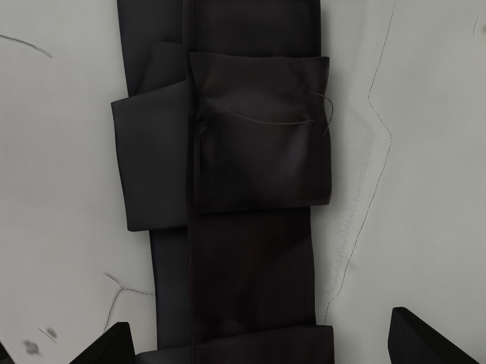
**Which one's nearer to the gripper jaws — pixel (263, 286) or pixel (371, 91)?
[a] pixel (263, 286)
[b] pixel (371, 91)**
[a] pixel (263, 286)

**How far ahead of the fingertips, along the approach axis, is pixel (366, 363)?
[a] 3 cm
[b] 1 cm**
[a] 3 cm

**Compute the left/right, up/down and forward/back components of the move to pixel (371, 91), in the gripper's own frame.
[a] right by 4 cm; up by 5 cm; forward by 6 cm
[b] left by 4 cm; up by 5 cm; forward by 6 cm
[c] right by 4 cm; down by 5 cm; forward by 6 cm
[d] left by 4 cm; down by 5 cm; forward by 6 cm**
[a] right by 4 cm; up by 5 cm; forward by 6 cm

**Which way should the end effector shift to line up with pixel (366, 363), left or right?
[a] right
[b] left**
[a] right

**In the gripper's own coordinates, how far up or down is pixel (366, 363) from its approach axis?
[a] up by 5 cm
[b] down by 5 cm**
[b] down by 5 cm

